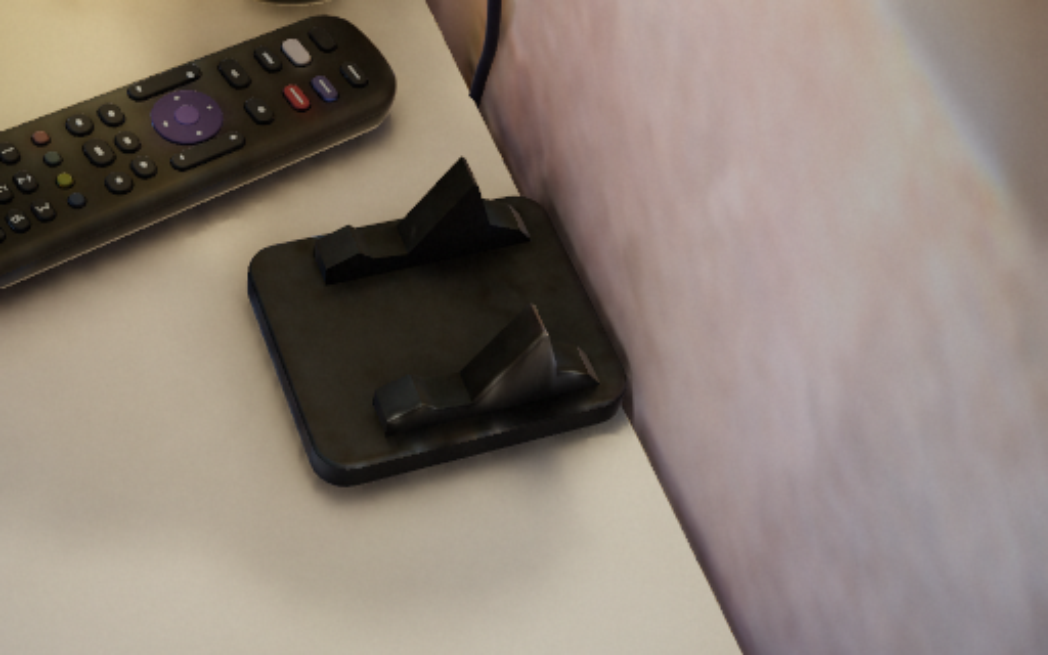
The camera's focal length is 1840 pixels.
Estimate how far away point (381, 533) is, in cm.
58.0
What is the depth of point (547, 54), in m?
0.623
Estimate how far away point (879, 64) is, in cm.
43.3
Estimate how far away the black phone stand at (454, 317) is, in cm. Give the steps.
True span ~ 11.1 cm
Opposite edges: (280, 383), (576, 272)
Apparent span = sqrt((576 - 280)**2 + (383 - 272)**2) = 316 px
Depth = focal length * true span / apparent span = 1840 * 11.1 / 316 = 64.6 cm
